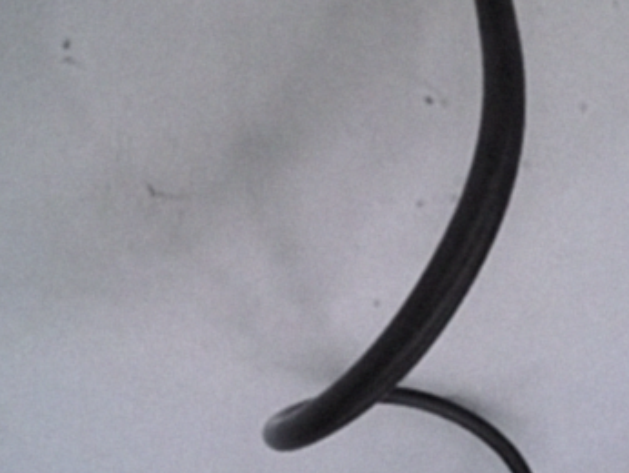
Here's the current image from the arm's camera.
The spot at pixel 446,277 sits 0.063m from the camera.
From the lens, the black power cord at pixel 484,222 is about 0.062m away.
In camera coordinates, the spot at pixel 451,271 has a depth of 0.063m.
